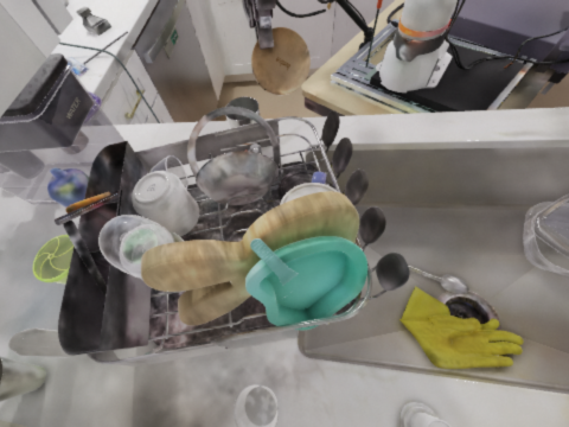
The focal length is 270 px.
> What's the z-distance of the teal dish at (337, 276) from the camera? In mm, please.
339mm
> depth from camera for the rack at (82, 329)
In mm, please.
294mm
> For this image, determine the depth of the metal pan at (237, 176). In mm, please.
374mm
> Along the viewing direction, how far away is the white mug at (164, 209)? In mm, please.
360mm
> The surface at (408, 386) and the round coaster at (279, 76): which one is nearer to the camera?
The surface at (408, 386)
